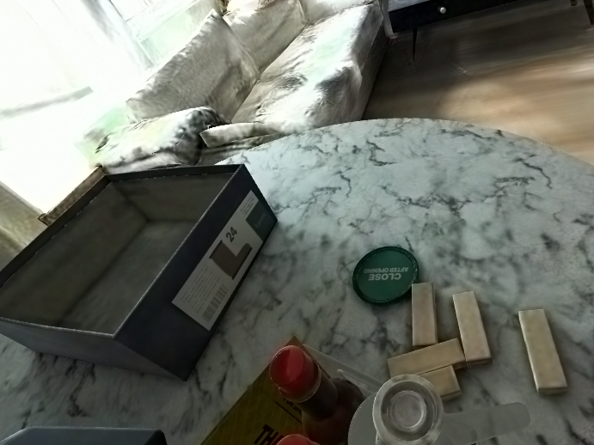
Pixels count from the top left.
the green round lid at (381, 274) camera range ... 47.0 cm.
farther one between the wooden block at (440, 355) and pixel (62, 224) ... Pixel (62, 224).
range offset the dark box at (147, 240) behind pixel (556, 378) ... 45.6 cm.
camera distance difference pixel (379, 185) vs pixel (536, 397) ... 28.4 cm.
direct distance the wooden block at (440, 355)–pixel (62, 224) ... 61.4 cm.
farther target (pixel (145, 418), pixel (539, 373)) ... Pixel (145, 418).
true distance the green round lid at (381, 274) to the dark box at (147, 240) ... 46.5 cm.
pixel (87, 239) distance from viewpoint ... 71.8 cm.
